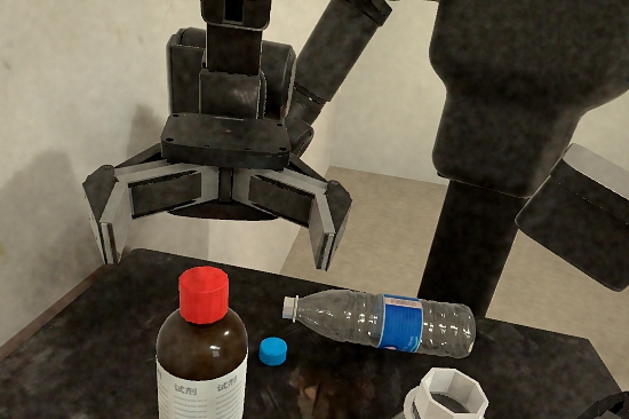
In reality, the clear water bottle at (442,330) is 6.2 centimeters wide.
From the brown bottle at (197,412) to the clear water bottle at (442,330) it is 28.2 centimeters.
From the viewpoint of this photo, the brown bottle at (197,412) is 32.2 centimeters away.
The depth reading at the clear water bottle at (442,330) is 47.2 centimeters.
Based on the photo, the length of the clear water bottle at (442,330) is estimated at 21.8 centimeters.
